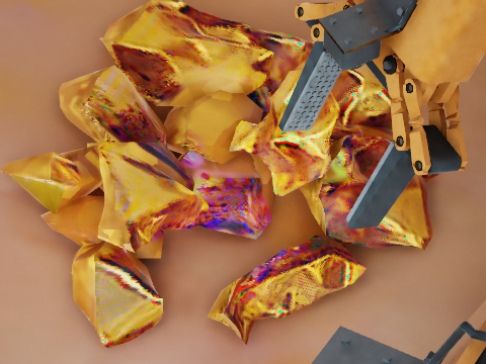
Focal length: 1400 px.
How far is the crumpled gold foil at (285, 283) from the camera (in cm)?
93.0
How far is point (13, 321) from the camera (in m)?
0.878
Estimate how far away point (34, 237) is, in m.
0.925
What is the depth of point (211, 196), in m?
0.929
